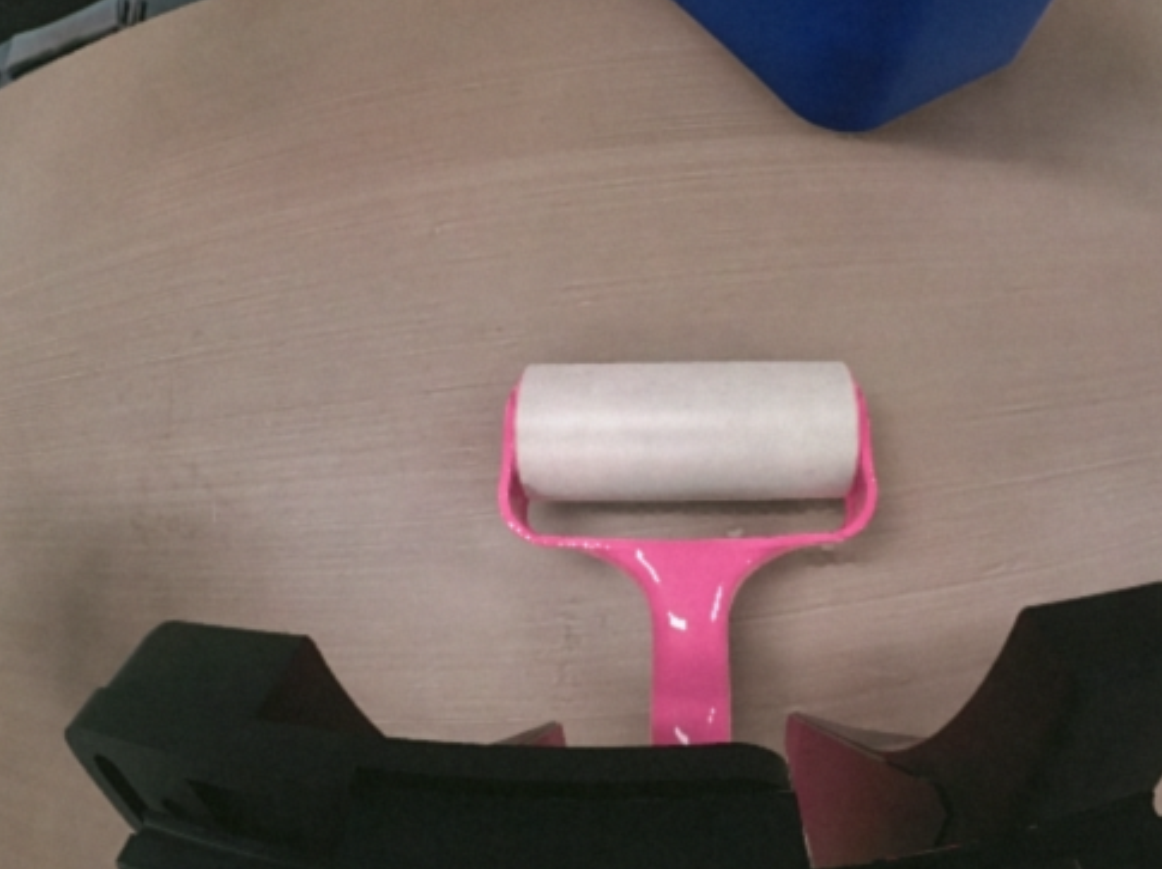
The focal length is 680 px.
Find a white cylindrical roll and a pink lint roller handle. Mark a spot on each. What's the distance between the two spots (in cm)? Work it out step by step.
White cylindrical roll: at (763, 420), depth ≈ 19.0 cm
Pink lint roller handle: at (681, 700), depth ≈ 16.6 cm
Gap across the image ≈ 7.7 cm
Depth gap = 19.0 - 16.6 = 2.4 cm
Straight-line distance = sqrt(gap across the image^2 + depth gap^2) = sqrt(7.7^2 + 2.4^2) = 8.1 cm
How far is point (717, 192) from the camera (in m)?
0.264
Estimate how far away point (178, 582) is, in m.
0.215
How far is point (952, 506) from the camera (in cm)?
22.4
